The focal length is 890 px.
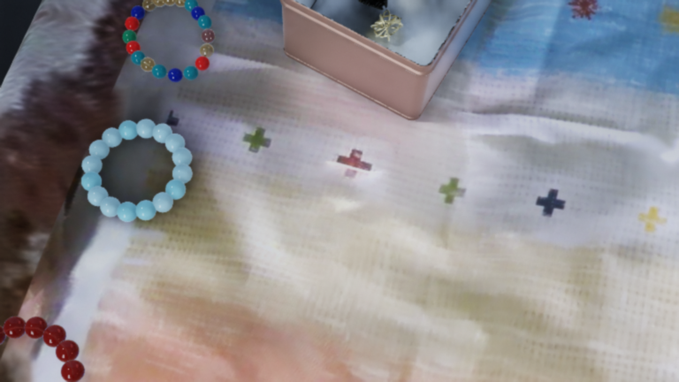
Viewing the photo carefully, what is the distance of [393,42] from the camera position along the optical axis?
59.6cm

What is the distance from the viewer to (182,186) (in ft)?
1.789

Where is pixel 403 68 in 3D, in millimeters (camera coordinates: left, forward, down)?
(-38, 524, -72)

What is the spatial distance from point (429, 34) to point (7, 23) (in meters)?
0.584

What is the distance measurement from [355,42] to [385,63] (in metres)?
0.022

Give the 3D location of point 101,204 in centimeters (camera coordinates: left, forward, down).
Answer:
(14.5, 54.1, 0.8)

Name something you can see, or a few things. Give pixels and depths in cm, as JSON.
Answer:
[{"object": "light blue bead bracelet", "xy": [95, 191], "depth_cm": 54.2}, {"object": "dark red bead bracelet", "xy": [69, 374], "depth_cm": 49.7}, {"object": "gold wire ornament", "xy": [386, 26], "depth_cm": 58.4}, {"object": "multicolor bead bracelet", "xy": [205, 21], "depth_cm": 59.1}]

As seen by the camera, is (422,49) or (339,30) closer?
(339,30)

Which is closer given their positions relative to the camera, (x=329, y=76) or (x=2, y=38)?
(x=329, y=76)

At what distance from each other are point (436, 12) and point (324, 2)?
0.077 meters

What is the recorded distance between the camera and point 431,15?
0.605m

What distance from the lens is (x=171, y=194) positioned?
1.784ft

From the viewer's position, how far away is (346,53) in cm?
54.8

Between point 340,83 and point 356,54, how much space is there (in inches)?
1.74

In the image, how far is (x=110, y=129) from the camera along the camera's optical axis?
1.838 ft

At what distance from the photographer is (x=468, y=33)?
58.6 cm

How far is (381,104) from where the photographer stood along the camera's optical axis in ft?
1.896

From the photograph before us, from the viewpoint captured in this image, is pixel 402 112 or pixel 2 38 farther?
pixel 2 38
